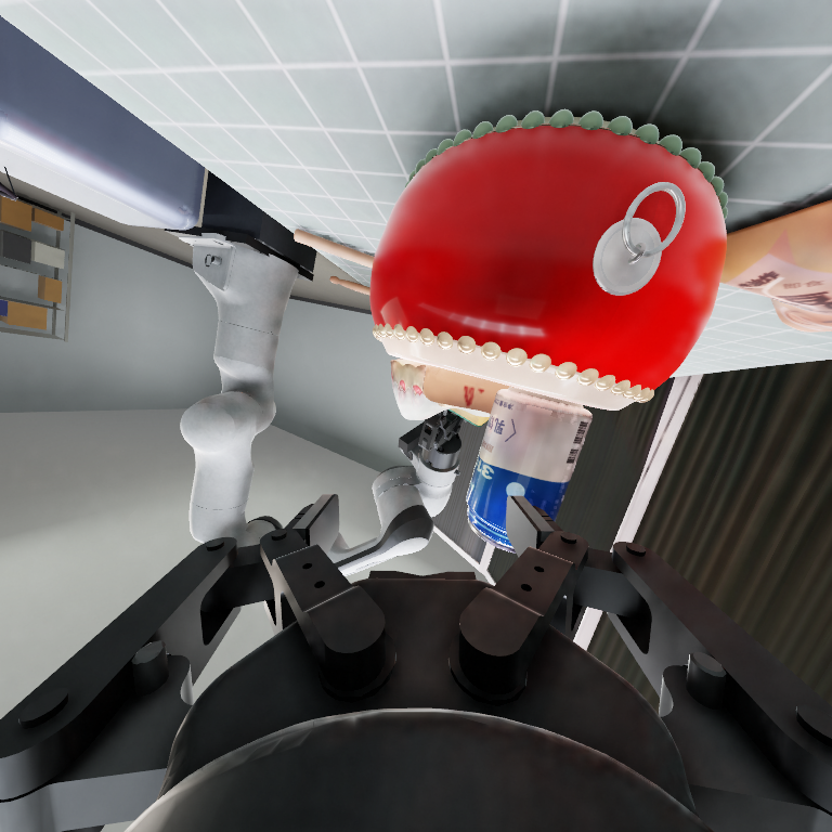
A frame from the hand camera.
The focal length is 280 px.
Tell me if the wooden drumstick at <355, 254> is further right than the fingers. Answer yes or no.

No

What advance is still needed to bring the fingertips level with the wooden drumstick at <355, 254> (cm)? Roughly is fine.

27

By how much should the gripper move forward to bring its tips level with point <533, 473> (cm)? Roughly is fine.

4

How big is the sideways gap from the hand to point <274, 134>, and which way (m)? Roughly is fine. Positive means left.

0.11

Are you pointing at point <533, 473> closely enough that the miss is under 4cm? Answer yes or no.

No

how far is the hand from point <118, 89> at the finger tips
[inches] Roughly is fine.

15

